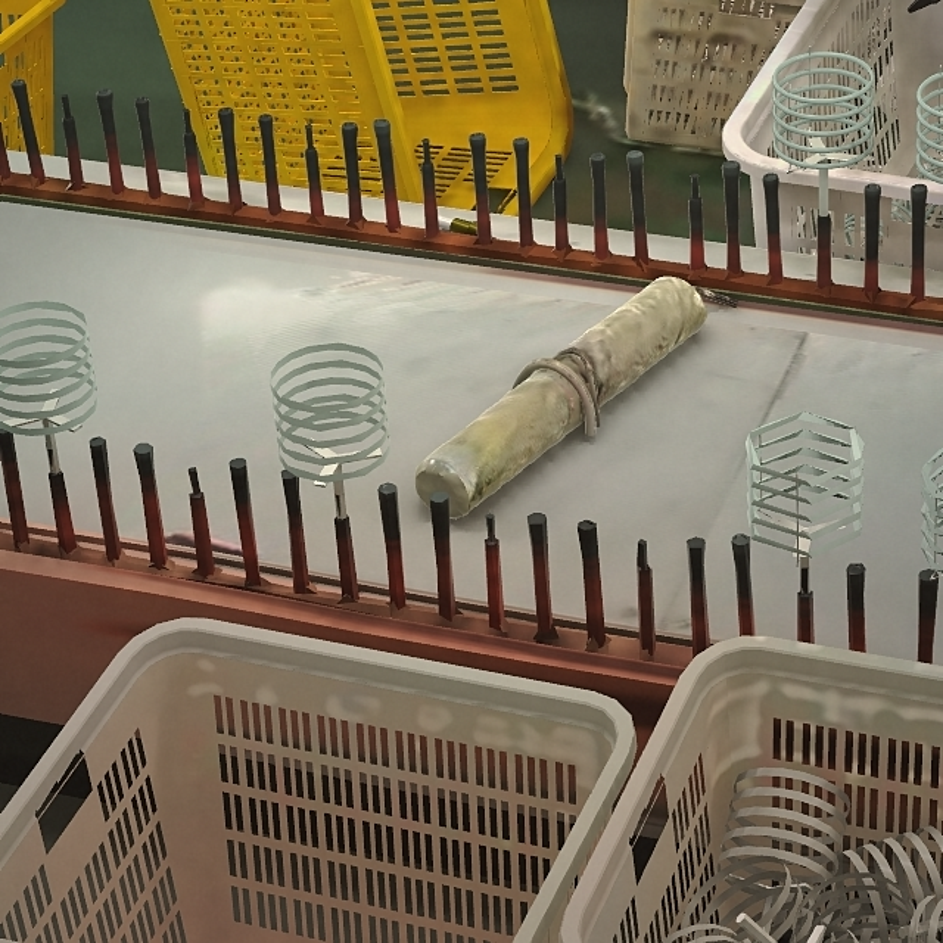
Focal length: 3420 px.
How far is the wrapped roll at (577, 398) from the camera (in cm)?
369.8
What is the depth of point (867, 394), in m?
3.693
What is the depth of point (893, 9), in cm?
486.2
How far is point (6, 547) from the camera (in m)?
3.551
